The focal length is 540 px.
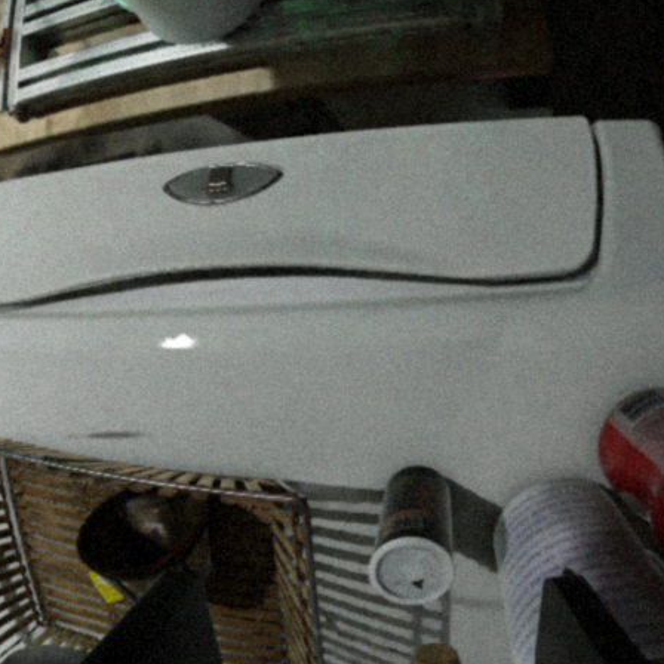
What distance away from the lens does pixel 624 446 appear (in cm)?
26.1

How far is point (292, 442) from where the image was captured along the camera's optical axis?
33.9cm

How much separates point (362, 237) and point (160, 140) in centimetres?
111.2

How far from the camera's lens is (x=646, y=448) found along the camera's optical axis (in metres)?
0.242

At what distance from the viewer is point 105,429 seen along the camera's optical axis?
14.33 inches

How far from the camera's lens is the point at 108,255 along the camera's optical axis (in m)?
0.378

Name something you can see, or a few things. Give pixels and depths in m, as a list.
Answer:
- white appliance [519,196]: 0.331 m
- small container [409,569]: 0.246 m

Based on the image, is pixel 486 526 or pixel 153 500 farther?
pixel 153 500

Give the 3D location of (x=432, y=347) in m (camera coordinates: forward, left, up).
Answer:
(0.315, -0.059, -0.010)

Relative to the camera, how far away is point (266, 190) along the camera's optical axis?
0.372 metres

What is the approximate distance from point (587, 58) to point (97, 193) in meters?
1.150

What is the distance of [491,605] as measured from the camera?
336 millimetres

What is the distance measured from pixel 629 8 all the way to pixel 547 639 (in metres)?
1.421

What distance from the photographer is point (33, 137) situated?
49.8 centimetres

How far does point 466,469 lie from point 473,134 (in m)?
0.231

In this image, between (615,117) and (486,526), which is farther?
(615,117)

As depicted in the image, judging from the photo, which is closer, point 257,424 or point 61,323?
point 257,424

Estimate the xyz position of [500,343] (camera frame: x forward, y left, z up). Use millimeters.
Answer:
(308, -99, -8)
